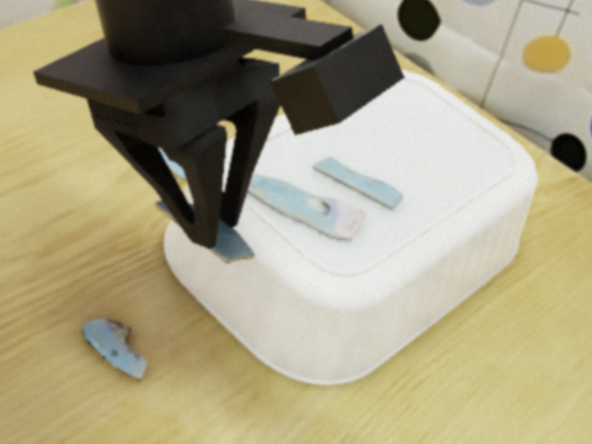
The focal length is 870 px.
Q: I want to know how far the spot at pixel column 336, row 34 is from the camera. (Unit: centimetres) A rough figure will do.
A: 32 cm
Q: Which one is closer to the lens, the spot at pixel column 557, row 187 or the spot at pixel column 265, row 293, in this image?
A: The spot at pixel column 265, row 293
Q: The spot at pixel column 358, row 219 — depth? (Unit: centimetres) A rough figure will do.
A: 50 cm
Q: From this vantage point, how far off is the spot at pixel column 421, row 230? (Unit: centimetres) A rough figure will do.
A: 51 cm
Q: Estimate the distance from the camera to the spot at pixel column 253, row 417. (Unit: centimetres) A rough figure will do.
A: 48 cm
Q: Would you say the spot at pixel column 269, row 402 lies more than 30 cm from where the camera is? Return a boolean.
A: True
Q: If you measured straight from the spot at pixel column 421, row 230 to the spot at pixel column 336, row 34 with a ruler, what would you get? (Unit: centimetres) A rough figure will do.
A: 21 cm
